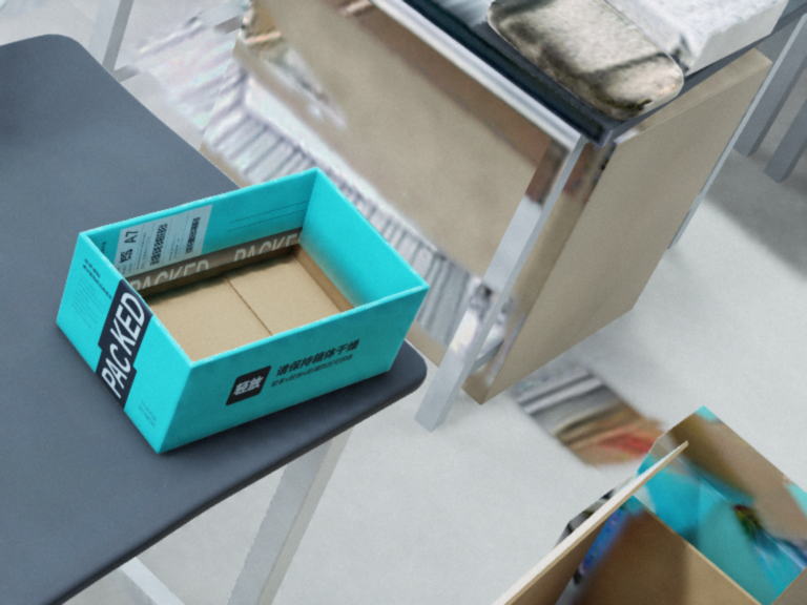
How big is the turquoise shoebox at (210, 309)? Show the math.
Actual span ≈ 38.9 cm
Opposite edges: (82, 357), (391, 244)
Span in pixels = √((391 − 82)² + (357 − 244)²) = 329 px
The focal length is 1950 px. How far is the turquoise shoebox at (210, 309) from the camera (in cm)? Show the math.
Depth = focal length × actual span / span in pixels = 1950 × 38.9 / 329 = 230.6 cm
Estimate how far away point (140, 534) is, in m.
2.077
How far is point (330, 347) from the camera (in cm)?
223.6
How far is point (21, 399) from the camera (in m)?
2.156
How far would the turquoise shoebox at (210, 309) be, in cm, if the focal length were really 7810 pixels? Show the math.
Depth = focal length × actual span / span in pixels = 7810 × 38.9 / 329 = 923.4 cm
